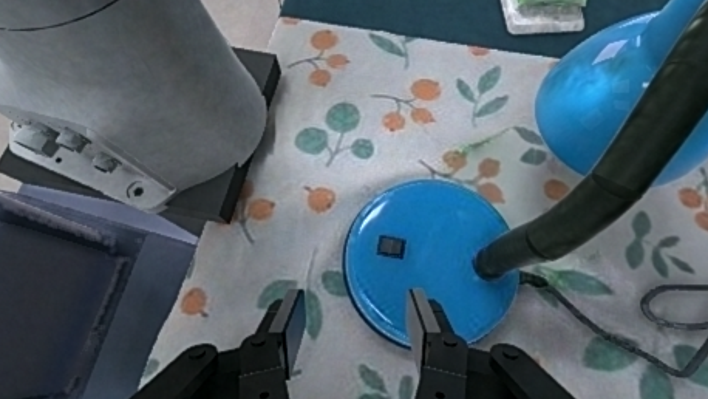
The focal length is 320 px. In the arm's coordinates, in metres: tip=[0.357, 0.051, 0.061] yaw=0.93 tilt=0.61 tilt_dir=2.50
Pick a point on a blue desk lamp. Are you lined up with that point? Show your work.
Blue desk lamp: pixel (464, 251)
Going straight down, the gripper lands at: (357, 318)
Error right in the picture ~ 0.084 m
Error up in the picture ~ 0.050 m
Picture right, in the arm's axes = (cos(yaw), sin(yaw)) = (cos(0.93), sin(0.93)) = (0.598, 0.802)
Picture up, in the arm's axes = (-sin(yaw), cos(yaw)) = (-0.802, 0.598)
Move = error right * picture right + error up * picture up = 0.084 * (0.598, 0.802) + 0.050 * (-0.802, 0.598) = (0.010, 0.097) m
Target = tip + move = (0.357, 0.051) + (0.010, 0.097) = (0.367, 0.148) m
Length of the move = sqrt(0.010**2 + 0.097**2) = 0.098 m
Lined up (within 0.02 m)? 0.098 >= 0.02, so no
